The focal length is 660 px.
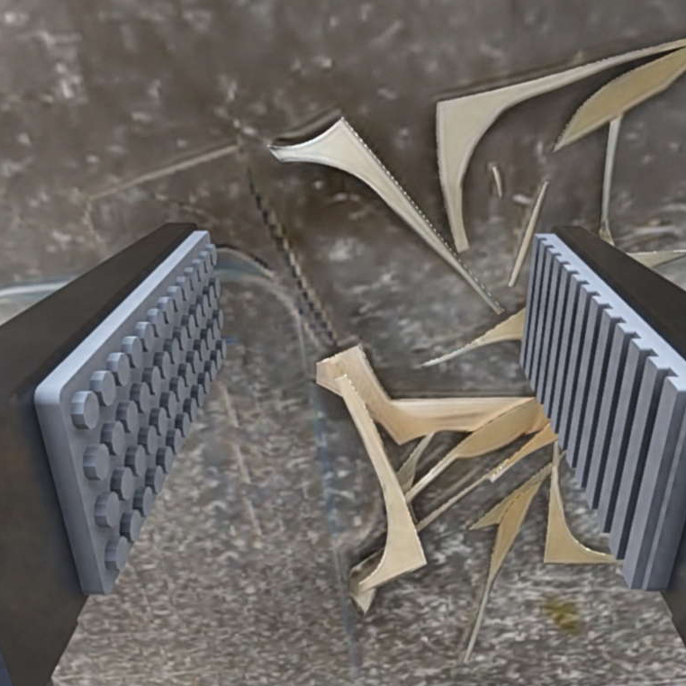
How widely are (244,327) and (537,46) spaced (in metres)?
0.093

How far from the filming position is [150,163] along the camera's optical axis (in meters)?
0.154

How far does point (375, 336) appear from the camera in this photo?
0.549 feet

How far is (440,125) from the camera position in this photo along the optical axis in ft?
0.479

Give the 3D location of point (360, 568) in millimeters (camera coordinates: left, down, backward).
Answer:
(-5, 66, -188)

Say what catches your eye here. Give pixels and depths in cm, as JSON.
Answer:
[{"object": "thin offcut", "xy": [472, 122], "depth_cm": 14.6}, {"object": "small offcut", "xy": [353, 152], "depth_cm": 14.7}, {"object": "tan offcut", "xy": [529, 418], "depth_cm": 17.1}]

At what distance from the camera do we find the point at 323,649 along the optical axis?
0.680ft

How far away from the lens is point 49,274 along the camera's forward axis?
0.164 meters

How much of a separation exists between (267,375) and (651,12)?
0.395 ft

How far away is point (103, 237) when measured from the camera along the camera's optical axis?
6.31 inches

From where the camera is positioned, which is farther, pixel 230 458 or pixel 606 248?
pixel 230 458

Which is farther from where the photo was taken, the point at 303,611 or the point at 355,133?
the point at 303,611

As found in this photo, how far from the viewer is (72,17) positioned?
144 millimetres

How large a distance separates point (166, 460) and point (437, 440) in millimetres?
113

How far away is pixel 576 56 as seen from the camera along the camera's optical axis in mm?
143

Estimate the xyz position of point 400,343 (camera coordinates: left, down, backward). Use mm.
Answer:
(-15, 0, -168)

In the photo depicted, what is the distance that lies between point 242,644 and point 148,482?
0.519 feet

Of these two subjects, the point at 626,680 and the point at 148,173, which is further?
the point at 626,680
